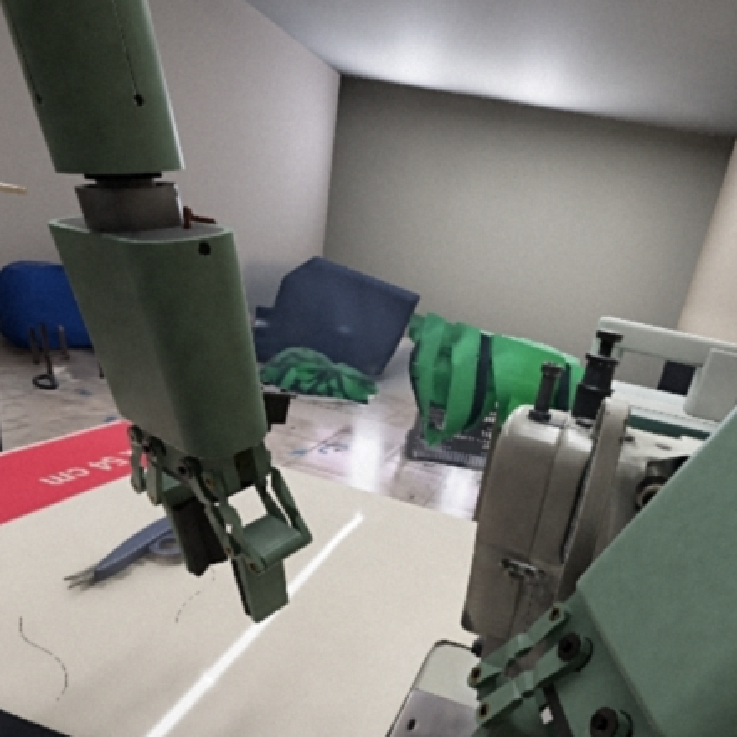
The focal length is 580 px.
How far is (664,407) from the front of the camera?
1594 mm

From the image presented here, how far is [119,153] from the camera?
25.1cm

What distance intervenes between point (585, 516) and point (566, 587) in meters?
0.034

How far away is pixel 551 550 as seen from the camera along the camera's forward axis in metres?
0.256

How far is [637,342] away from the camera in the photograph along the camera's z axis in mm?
1573

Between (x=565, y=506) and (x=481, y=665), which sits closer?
(x=481, y=665)

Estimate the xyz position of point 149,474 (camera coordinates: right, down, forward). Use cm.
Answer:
(-11.6, 6.2, 33.6)

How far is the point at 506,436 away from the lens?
0.263 meters

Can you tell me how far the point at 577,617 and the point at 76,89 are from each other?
25.8 centimetres

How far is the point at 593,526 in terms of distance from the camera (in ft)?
0.708

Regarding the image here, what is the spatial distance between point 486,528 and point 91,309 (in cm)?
20.6

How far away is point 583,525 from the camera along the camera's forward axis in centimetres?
21.7

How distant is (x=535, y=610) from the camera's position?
0.274 metres

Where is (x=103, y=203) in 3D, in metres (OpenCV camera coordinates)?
(-0.098, -0.059, 0.261)

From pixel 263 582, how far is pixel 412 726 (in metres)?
0.143

